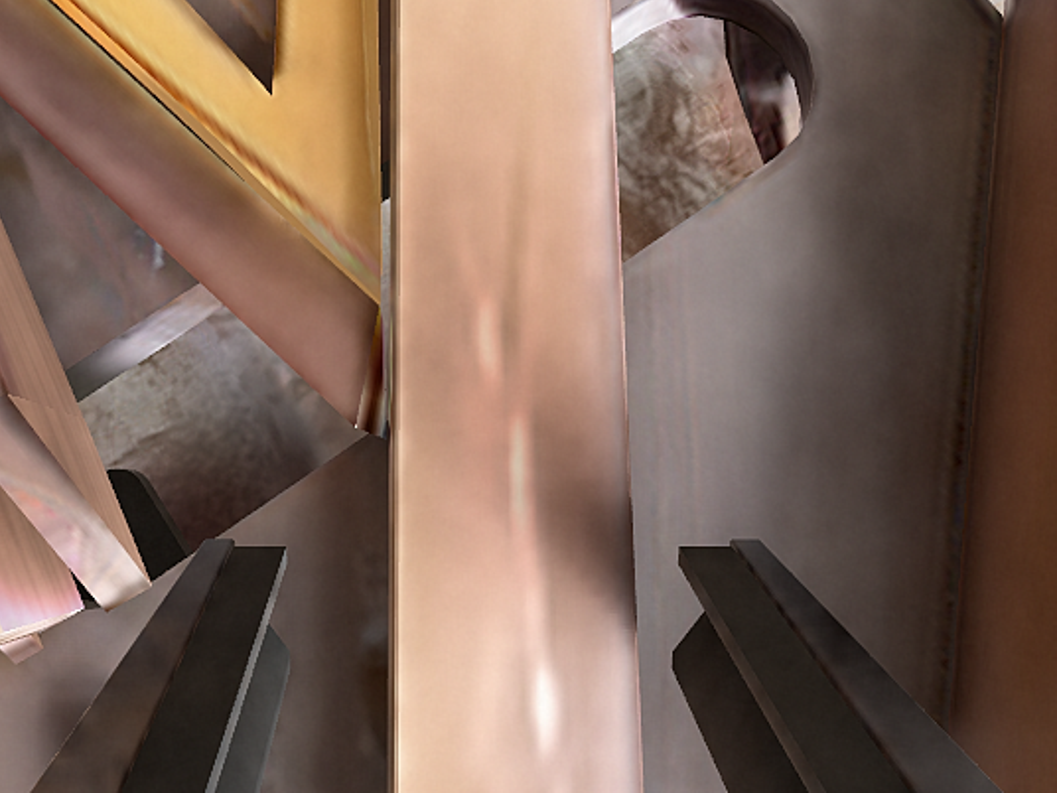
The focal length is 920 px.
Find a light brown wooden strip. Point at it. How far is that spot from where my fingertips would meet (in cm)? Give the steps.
Where the fingertips would meet: at (479, 589), depth ≈ 13.7 cm
Light brown wooden strip: at (468, 81), depth ≈ 15.1 cm
Forward = object depth - fingertip depth = 15.1 - 13.7 = 1.4 cm
Right of the fingertips ≈ -0.1 cm
Down from the fingertips ≈ -8.0 cm
Total distance = sqrt(forward^2 + right^2 + down^2) = sqrt(1.4^2 + (-0.1)^2 + (-8.0)^2) = 8.1 cm
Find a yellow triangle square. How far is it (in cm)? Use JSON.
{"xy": [312, 308], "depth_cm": 15.2}
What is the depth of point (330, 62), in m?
0.173
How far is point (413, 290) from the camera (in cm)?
14.4
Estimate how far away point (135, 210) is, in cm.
15.2
